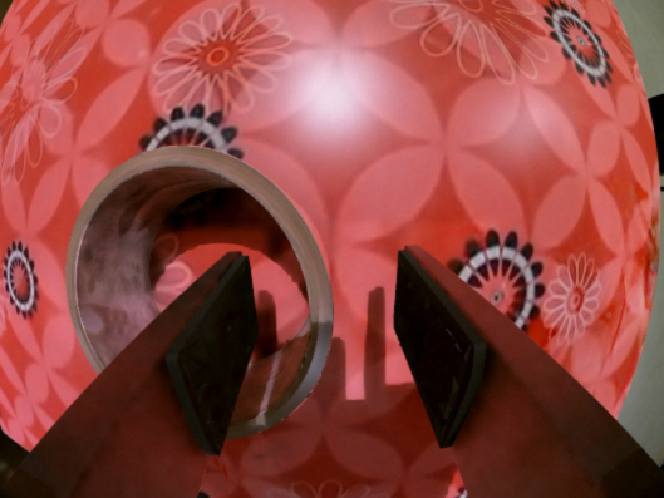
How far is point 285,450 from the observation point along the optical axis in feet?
0.405

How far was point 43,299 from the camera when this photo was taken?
0.113 meters

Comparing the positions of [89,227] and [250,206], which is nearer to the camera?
[89,227]

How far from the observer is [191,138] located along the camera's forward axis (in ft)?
0.362

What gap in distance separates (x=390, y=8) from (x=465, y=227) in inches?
4.42

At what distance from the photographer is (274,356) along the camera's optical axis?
0.373 feet

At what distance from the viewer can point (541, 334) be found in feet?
0.402

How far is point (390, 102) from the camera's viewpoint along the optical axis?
11.1 cm

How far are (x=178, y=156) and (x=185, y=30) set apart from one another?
101 millimetres

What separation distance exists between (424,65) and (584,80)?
0.117 meters

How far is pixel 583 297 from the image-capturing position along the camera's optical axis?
0.400 feet

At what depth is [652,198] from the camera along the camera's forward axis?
0.119m

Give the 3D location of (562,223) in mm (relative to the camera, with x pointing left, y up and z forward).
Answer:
(-119, 13, 118)

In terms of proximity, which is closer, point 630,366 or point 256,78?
point 256,78

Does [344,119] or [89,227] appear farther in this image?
[344,119]

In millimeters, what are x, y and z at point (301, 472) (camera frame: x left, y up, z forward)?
(15, -120, 125)

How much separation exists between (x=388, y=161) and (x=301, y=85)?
1.92 inches
